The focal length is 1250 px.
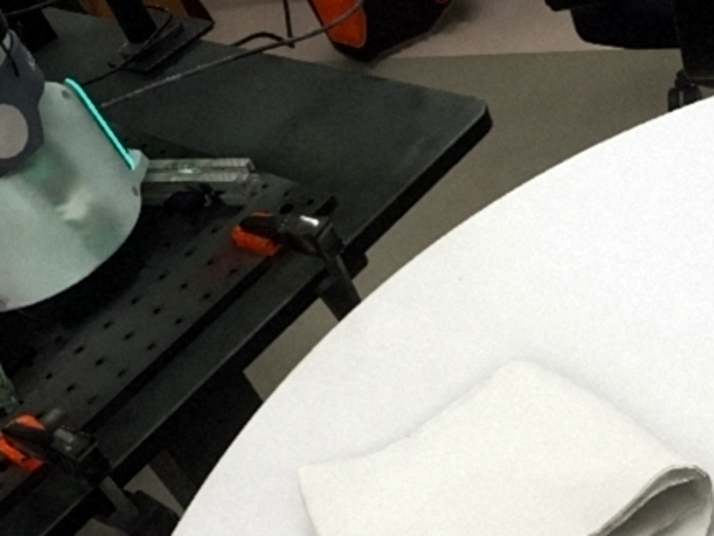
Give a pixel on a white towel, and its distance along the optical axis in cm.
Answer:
(531, 520), 60.1 cm

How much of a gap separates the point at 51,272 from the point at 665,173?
0.412 meters

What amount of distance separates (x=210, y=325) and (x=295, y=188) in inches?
5.05

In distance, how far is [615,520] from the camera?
1.923 feet

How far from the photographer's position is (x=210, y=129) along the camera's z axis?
1044 mm

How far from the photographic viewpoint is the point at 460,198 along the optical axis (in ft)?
7.089

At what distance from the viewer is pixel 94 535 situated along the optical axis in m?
1.874

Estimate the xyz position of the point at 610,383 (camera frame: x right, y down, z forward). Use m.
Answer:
(0.142, 0.065, 0.687)

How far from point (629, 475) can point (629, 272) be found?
0.636ft

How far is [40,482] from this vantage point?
79.1 cm

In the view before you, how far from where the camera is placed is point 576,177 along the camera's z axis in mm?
840

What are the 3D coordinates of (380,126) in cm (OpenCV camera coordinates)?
(1.9, -10.6, 95.4)

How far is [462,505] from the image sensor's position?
625 mm

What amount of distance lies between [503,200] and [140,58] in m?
0.444

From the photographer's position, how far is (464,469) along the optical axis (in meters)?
0.643
